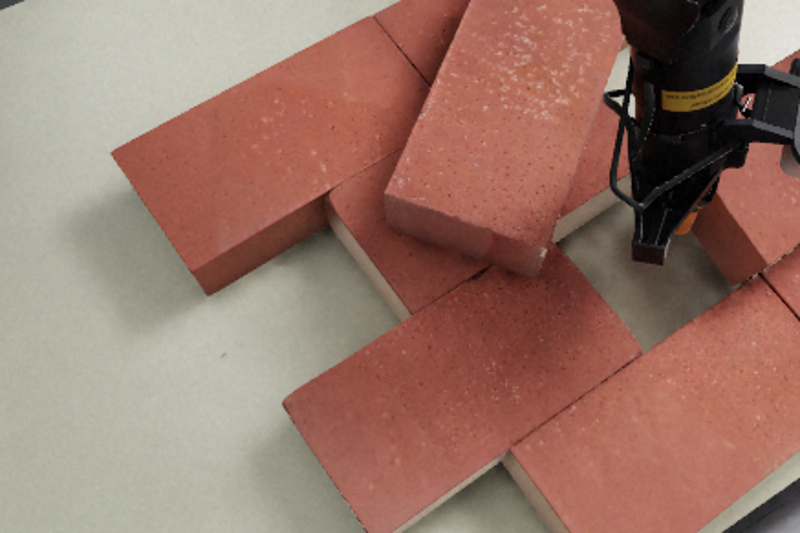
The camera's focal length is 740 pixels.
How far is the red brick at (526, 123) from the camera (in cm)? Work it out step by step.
Actual size ≈ 12.0 cm
Endpoints: (430, 88), (585, 145)
Size in pixels = √((585 − 430)² + (145 − 88)²) = 165 px
Depth = focal length × actual size ÷ size in pixels = 740 × 12.0 ÷ 165 = 53.8 cm
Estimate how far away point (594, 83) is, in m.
0.55
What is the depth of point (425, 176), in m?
0.51
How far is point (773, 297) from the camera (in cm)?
55.6
